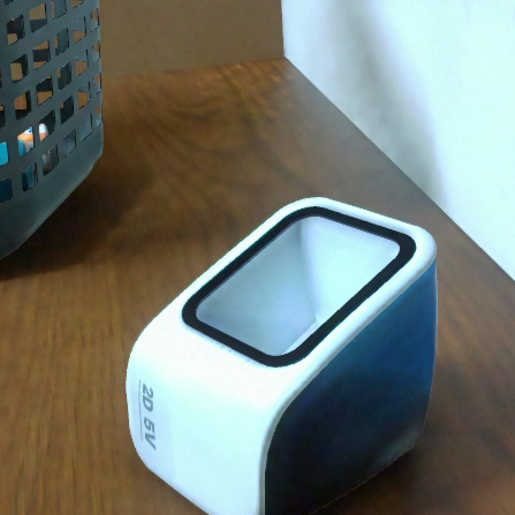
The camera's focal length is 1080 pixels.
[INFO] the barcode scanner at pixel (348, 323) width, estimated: 138 millimeters
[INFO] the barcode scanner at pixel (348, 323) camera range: 395 millimeters
